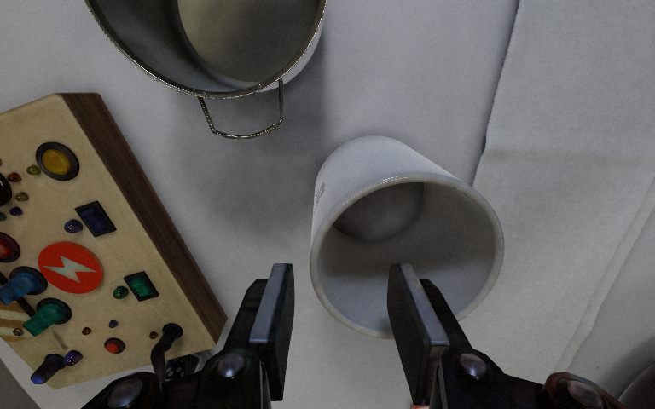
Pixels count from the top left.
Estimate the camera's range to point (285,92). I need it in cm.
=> 18.5 cm
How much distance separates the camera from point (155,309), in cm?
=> 20.9 cm
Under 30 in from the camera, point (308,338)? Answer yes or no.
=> yes
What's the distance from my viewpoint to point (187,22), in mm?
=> 169 mm
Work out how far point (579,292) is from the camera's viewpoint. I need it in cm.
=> 24.2 cm
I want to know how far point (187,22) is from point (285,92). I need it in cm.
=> 6.7 cm
